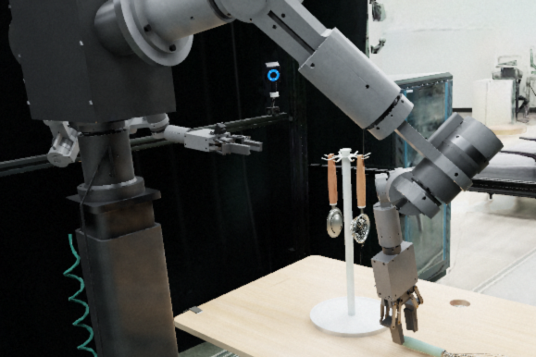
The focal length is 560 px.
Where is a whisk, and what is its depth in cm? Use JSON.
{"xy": [413, 343], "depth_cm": 121.7}
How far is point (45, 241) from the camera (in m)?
2.13
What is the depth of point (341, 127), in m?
2.55
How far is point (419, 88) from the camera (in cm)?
269.7
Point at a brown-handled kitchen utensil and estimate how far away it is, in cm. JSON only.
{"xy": [332, 174], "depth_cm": 131.2}
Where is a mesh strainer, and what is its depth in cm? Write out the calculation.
Location: (361, 196)
Edges: (359, 154), (359, 243)
Size in pixels = 243 − 154 = 89 px
Physical size ≈ 21.0 cm
Depth = focal length × physical size ÷ size in pixels = 560 × 21.0 ÷ 89 = 132.1 cm
